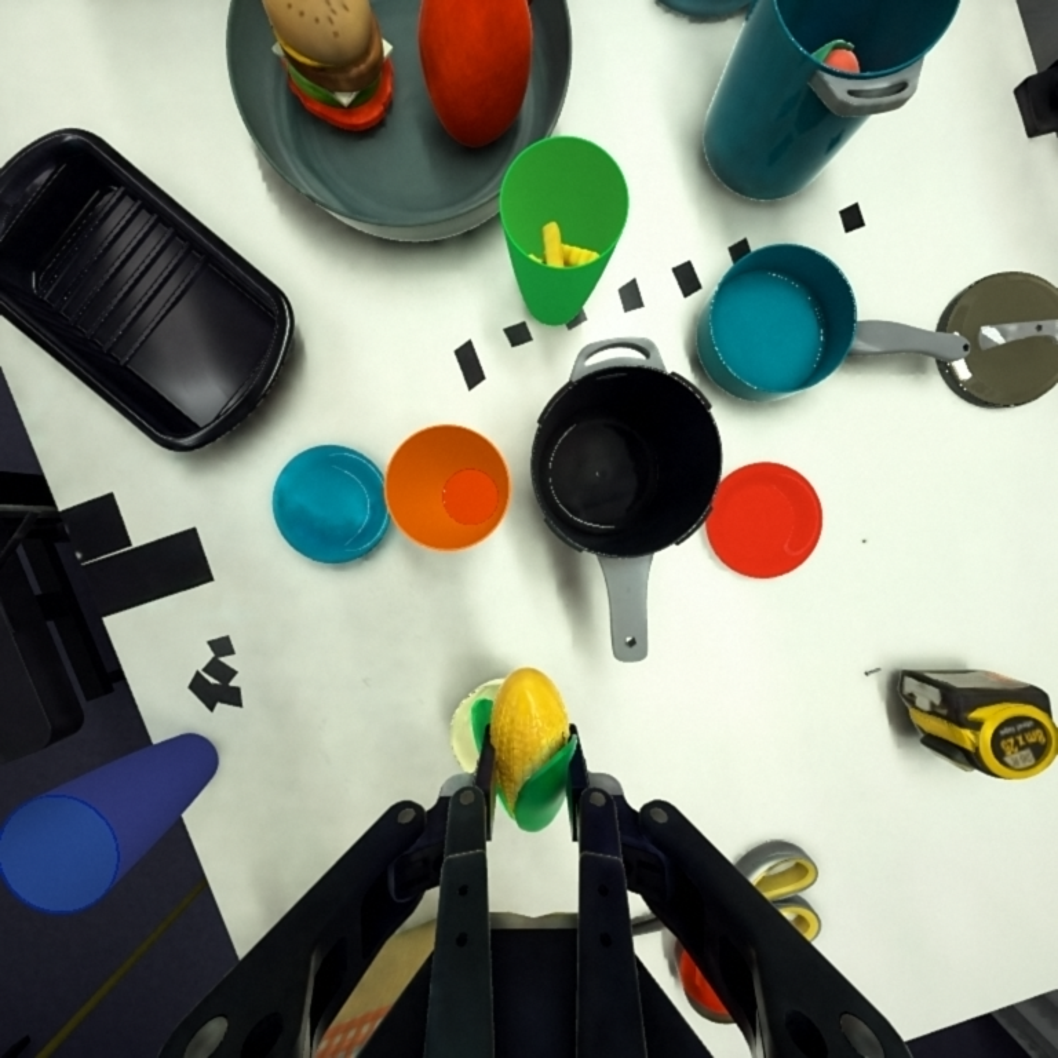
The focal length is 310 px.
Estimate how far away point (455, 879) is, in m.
0.08
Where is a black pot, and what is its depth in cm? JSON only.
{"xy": [594, 480], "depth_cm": 26.7}
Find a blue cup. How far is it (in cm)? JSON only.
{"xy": [81, 843], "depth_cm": 23.0}
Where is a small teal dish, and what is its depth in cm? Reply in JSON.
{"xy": [345, 502], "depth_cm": 27.0}
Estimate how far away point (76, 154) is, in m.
0.24
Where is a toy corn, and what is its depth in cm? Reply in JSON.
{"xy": [528, 795], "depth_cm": 12.2}
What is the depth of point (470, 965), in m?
0.06
